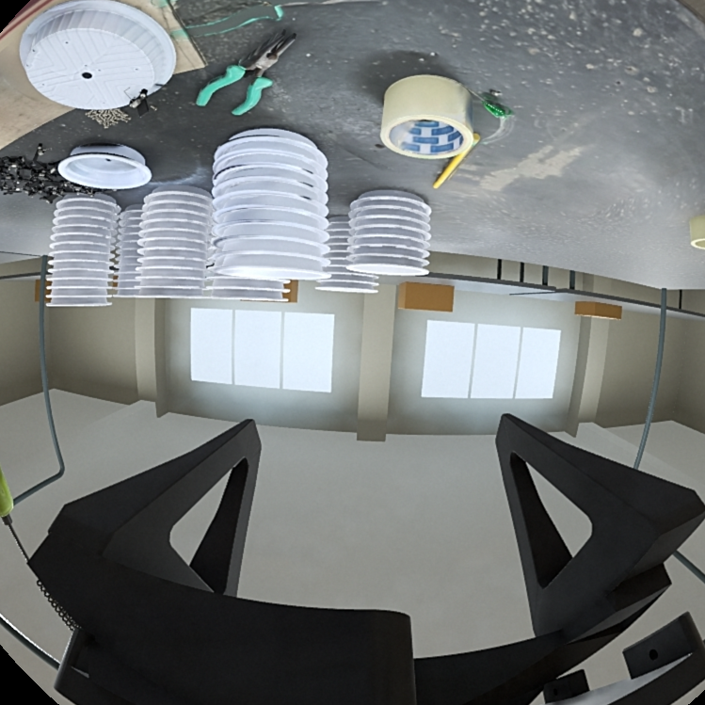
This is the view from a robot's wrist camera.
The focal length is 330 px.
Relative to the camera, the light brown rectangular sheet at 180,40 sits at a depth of 17.1 centimetres.
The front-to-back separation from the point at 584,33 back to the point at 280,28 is 5.7 centimetres.
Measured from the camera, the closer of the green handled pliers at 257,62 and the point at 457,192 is the green handled pliers at 257,62.
